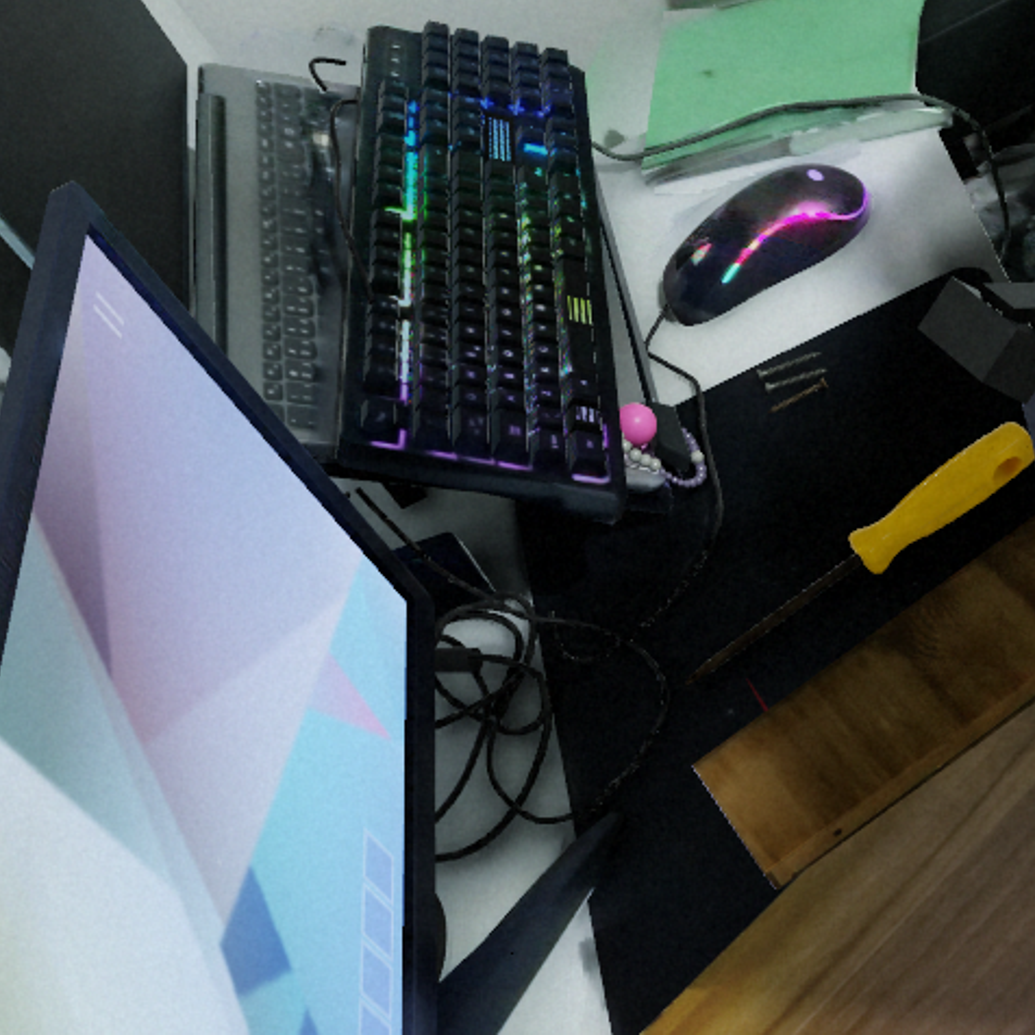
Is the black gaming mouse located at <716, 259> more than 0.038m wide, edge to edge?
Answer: Yes.
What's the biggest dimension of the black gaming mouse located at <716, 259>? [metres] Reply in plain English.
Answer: About 0.14m, I think.
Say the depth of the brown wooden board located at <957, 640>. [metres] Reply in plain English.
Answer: 0.82m.
